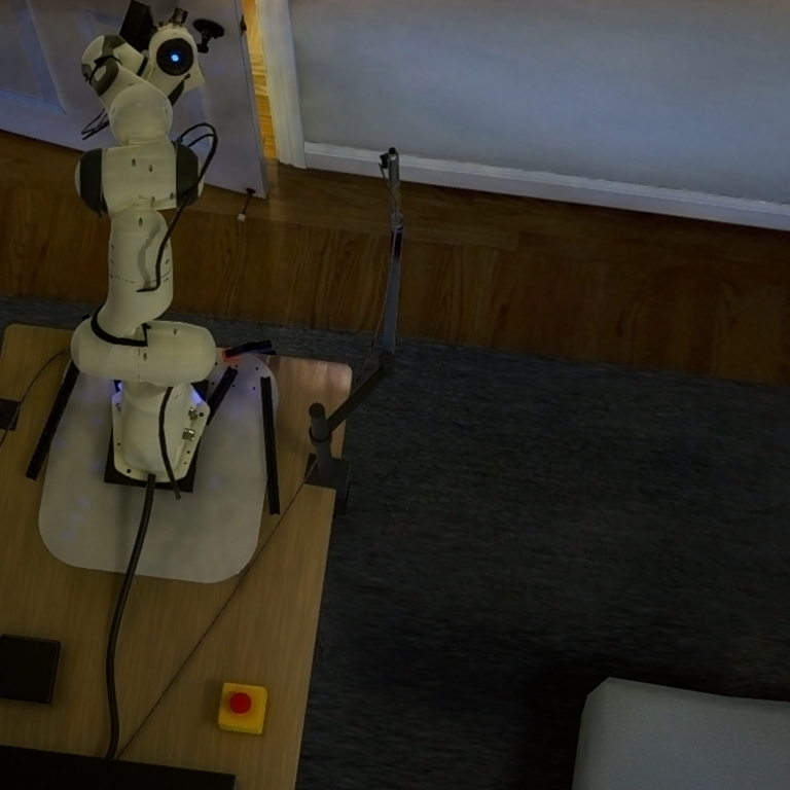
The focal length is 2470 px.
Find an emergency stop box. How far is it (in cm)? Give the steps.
Location: (236, 709)
Opposite edges: (239, 731), (245, 685)
Size in pixels = sqrt((245 - 239)^2 + (731 - 685)^2) = 46 px
Actual size: about 8.5 cm
Distance from the camera = focal length * actual size / size in pixels = 2470 * 8.5 / 46 = 456.4 cm
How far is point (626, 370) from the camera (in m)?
5.603
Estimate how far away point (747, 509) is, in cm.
550.8
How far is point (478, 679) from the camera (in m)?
5.401
